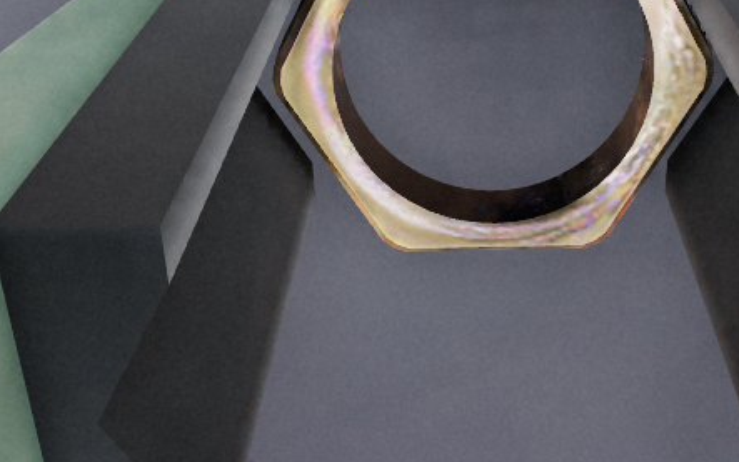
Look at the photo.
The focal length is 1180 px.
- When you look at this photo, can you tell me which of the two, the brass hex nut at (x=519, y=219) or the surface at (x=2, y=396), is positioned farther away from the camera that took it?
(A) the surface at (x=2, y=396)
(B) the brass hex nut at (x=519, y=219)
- B
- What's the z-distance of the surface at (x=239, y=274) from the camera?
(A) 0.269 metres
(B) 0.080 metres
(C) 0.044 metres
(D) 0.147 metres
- B
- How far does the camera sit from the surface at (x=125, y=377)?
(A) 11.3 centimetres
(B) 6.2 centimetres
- B
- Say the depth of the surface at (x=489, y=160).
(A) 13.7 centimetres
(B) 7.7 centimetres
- A
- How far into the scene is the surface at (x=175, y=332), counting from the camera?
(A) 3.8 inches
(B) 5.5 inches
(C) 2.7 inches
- C
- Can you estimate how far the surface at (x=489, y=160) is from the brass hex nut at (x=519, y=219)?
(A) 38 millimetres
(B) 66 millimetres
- A
